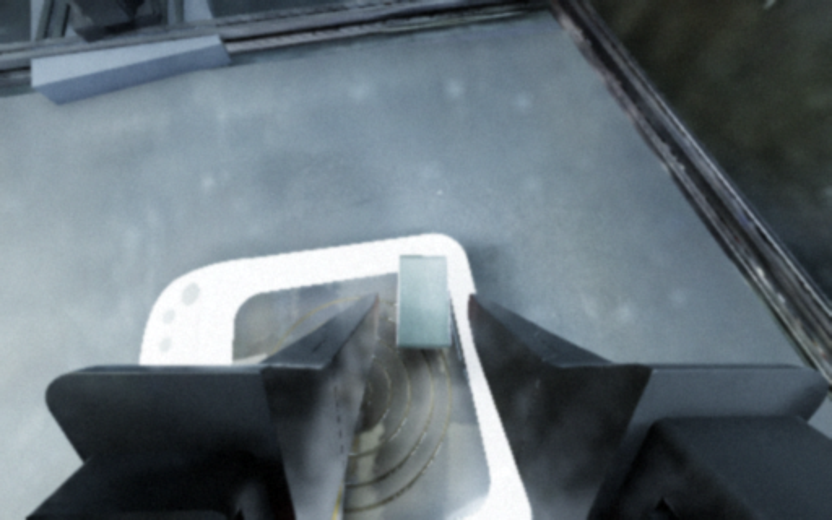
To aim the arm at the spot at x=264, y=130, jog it 12.5 centimetres left and 8.1 centimetres up.
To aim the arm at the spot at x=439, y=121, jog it 2.3 centimetres right and 9.0 centimetres up.
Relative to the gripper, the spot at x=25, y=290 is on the left.
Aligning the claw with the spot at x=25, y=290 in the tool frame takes 25.1 centimetres left and 2.0 centimetres down.
